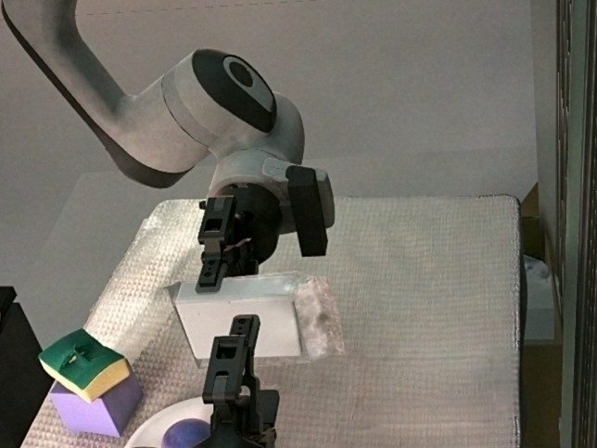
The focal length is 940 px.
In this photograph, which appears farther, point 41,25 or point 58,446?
point 58,446

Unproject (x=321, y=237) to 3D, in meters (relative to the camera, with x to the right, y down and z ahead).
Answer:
(0.023, 0.014, 0.951)

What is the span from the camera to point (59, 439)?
1131 millimetres

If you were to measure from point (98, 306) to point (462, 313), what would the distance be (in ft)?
1.64

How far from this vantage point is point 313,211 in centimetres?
93.1

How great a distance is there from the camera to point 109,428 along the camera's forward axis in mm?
1110

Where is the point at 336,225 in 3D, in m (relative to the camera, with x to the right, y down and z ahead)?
(0.055, 0.003, 1.370)

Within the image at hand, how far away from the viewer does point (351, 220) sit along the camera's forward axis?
1.38 m

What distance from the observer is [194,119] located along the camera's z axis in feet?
3.20

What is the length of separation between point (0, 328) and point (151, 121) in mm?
481

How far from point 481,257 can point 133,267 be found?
0.50 m

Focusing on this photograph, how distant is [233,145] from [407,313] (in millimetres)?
354

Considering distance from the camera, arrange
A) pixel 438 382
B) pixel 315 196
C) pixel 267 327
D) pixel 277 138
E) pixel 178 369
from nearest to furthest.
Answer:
pixel 267 327, pixel 315 196, pixel 277 138, pixel 438 382, pixel 178 369

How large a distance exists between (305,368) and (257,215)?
0.30 metres

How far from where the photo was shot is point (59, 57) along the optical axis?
97.5 centimetres

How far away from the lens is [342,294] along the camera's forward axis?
1.25m

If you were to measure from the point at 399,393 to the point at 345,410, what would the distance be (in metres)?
0.07

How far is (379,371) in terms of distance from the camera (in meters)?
1.13

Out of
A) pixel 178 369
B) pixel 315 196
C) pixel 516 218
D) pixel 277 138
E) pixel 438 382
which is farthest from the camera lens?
pixel 516 218

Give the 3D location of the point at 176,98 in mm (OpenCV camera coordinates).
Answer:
(-124, -127, 975)

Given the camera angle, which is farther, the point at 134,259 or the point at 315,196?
the point at 134,259

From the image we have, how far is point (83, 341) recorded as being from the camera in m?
1.11

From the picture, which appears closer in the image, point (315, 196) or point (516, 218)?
point (315, 196)
